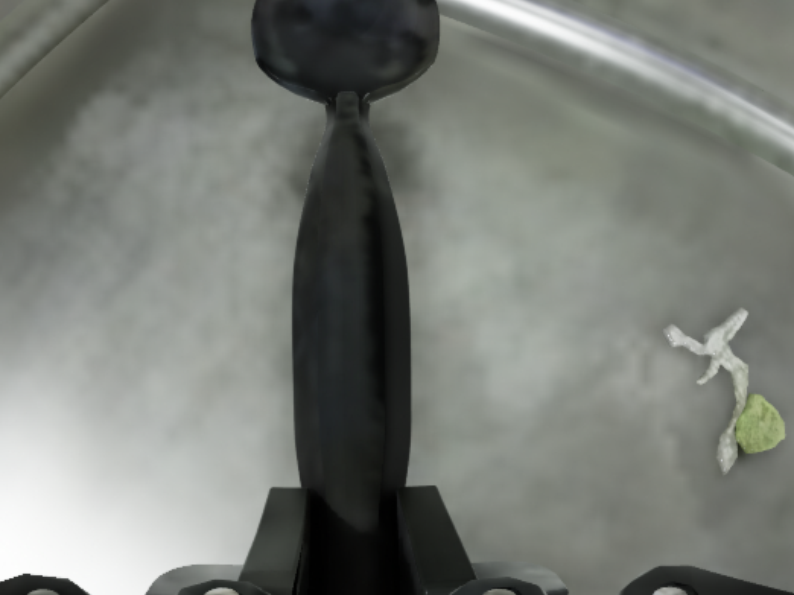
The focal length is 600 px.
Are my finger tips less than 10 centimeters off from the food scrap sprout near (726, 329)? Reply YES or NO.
NO
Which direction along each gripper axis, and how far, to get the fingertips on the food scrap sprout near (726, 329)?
right by 12.5 centimeters, up by 2.7 centimeters, forward by 6.6 centimeters
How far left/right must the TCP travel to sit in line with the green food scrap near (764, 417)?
right by 13.2 centimeters
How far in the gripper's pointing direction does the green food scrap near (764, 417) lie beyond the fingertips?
approximately 5.1 centimeters
